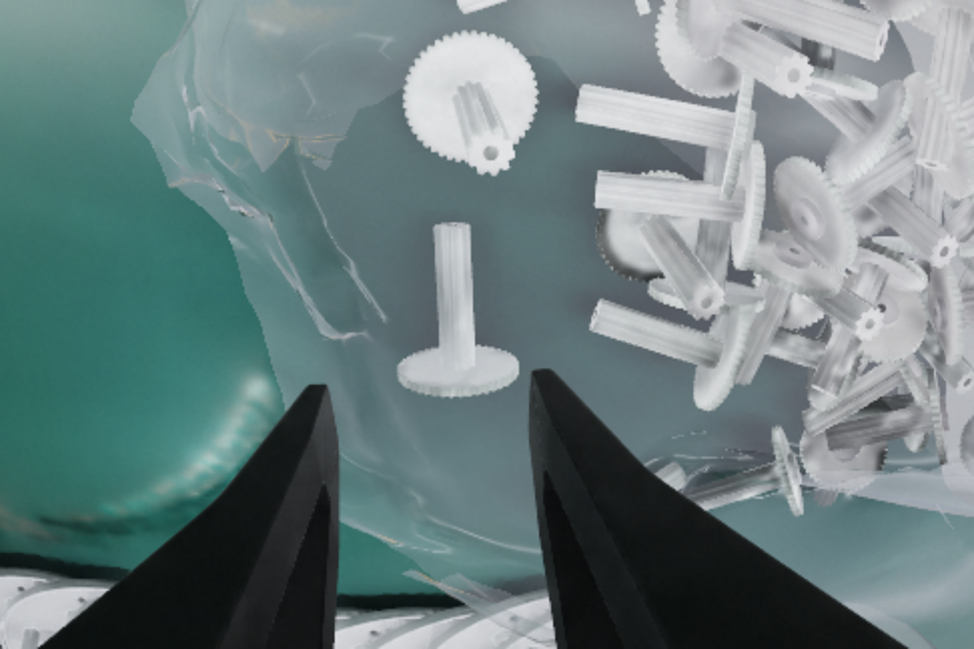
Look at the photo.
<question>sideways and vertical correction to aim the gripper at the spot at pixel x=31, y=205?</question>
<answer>Left 71 mm, up 19 mm</answer>
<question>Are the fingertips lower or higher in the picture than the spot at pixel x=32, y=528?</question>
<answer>Higher</answer>
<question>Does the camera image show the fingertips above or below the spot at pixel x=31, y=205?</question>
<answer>Below</answer>
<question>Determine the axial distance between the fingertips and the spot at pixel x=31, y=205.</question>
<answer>~28 mm</answer>
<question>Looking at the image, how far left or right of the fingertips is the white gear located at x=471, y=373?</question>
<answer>Right 7 mm</answer>
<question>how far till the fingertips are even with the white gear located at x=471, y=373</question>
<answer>~12 mm</answer>
